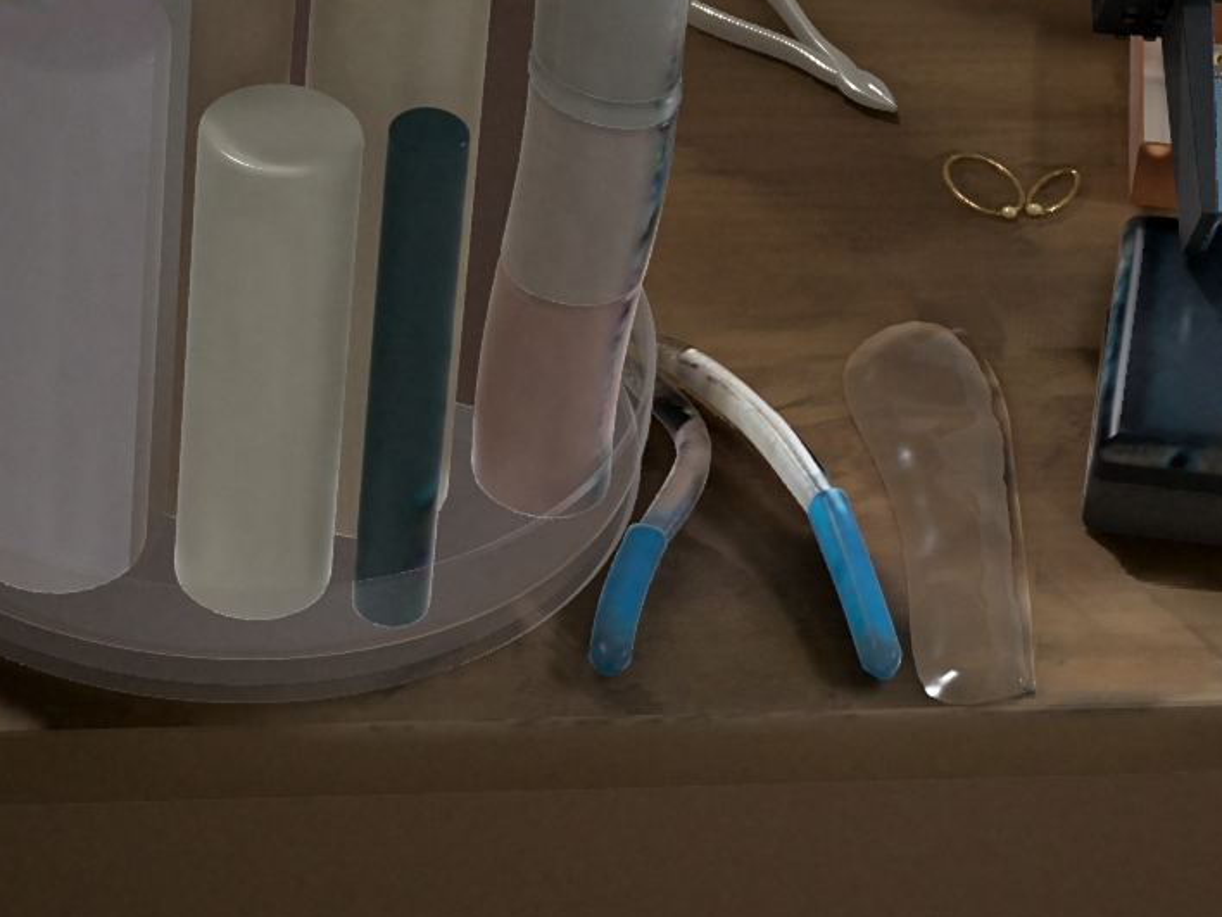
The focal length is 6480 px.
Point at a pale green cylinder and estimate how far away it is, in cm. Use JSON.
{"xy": [278, 341], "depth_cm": 158.8}
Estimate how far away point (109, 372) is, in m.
1.60
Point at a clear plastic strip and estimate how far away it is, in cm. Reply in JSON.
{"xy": [965, 643], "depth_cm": 169.2}
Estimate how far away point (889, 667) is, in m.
1.68
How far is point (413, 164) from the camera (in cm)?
155.8
